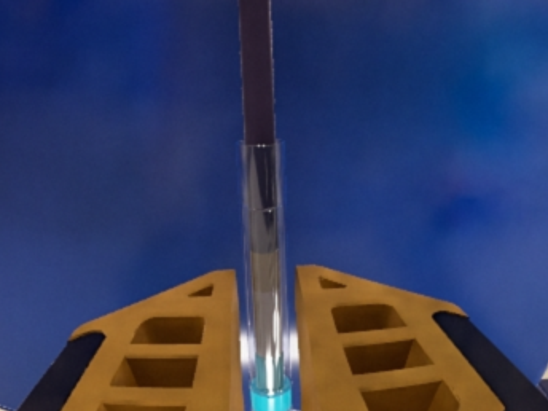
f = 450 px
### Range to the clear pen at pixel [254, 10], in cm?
It's roughly 7.3 centimeters from the lens.

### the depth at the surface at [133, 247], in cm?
Roughly 15.2 centimeters.

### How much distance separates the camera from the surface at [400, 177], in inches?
Depth: 5.7 inches.

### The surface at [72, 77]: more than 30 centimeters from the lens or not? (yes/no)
No

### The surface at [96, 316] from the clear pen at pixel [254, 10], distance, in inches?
About 5.3 inches apart.

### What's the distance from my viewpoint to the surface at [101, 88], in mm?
Around 136 millimeters.

